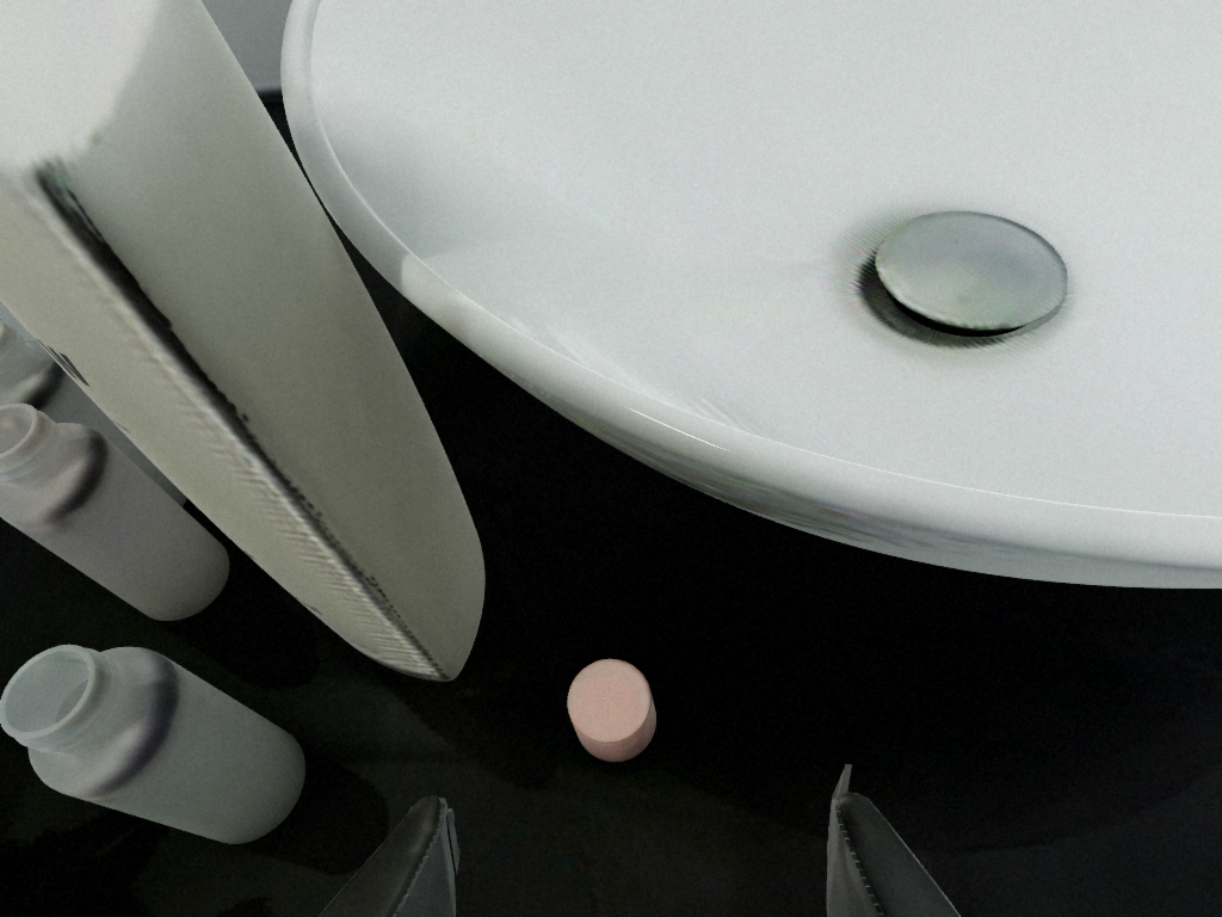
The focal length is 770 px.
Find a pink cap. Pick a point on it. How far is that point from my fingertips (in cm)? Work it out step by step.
Where the fingertips would meet: at (639, 828), depth ≈ 9.6 cm
Pink cap: at (606, 717), depth ≈ 20.8 cm
Ahead = object depth − fingertip depth = 20.8 − 9.6 = 11.2 cm
Right of the fingertips ≈ -0.5 cm
Down from the fingertips ≈ 2.4 cm
Total distance = √(ahead² + right² + down²) = √(11.2² + (-0.5)² + 2.4²) = 11.5 cm
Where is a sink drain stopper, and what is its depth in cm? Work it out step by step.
Location: (962, 262)
Opposite edges: (875, 271), (1066, 271)
Span in pixels = 1066 − 875 = 191 px
Physical span ≈ 6.7 cm
Distance from the camera = focal length × physical span / span in pixels = 770 × 6.7 / 191 = 27.0 cm
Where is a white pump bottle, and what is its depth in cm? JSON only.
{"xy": [180, 339], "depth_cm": 11.7}
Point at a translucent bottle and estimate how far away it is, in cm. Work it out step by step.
Location: (111, 754)
Opposite edges: (130, 814), (176, 662)
Span in pixels = √((176 − 130)² + (814 − 662)²) = 159 px
Physical span ≈ 3.5 cm
Distance from the camera = focal length × physical span / span in pixels = 770 × 3.5 / 159 = 16.9 cm
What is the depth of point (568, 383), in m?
0.131
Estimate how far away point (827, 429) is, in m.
0.233
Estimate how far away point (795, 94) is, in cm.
31.4
